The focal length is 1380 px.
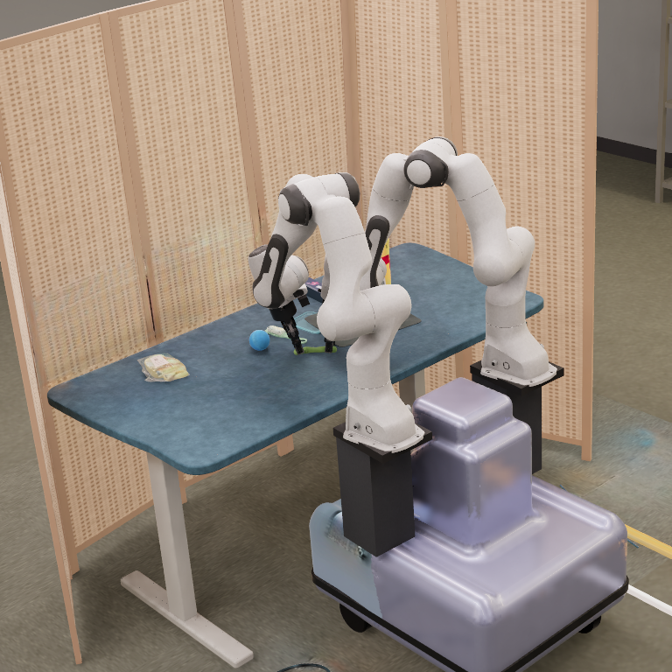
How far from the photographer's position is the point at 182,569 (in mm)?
4089

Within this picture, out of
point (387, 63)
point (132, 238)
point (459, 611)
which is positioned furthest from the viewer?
point (387, 63)

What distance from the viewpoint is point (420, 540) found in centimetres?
382.4

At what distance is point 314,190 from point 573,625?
138.2cm

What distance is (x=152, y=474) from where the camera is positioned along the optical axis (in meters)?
3.984

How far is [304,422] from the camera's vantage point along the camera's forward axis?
3.760 metres

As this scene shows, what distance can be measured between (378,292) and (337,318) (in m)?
0.137

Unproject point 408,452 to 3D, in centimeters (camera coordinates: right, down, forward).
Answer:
(19.2, 31.1, 368.2)

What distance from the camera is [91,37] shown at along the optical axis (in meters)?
4.031

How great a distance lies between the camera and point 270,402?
3855mm

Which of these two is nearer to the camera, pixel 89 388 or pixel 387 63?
pixel 89 388

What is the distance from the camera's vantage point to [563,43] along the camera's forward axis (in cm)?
428.6

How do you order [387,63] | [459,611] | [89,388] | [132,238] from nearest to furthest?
[459,611] → [89,388] → [132,238] → [387,63]

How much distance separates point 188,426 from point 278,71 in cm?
138.9

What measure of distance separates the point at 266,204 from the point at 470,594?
168.2cm

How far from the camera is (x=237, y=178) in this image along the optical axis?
456.1cm

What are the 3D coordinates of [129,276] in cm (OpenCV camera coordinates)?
(-65.5, -18.7, 436.9)

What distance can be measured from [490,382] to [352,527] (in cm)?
56.9

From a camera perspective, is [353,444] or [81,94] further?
[81,94]

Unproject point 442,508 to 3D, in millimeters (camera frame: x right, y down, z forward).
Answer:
(291, 473, 3777)

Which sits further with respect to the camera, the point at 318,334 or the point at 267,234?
the point at 267,234

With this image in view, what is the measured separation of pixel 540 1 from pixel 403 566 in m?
1.800

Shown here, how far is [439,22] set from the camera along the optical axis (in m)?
4.457
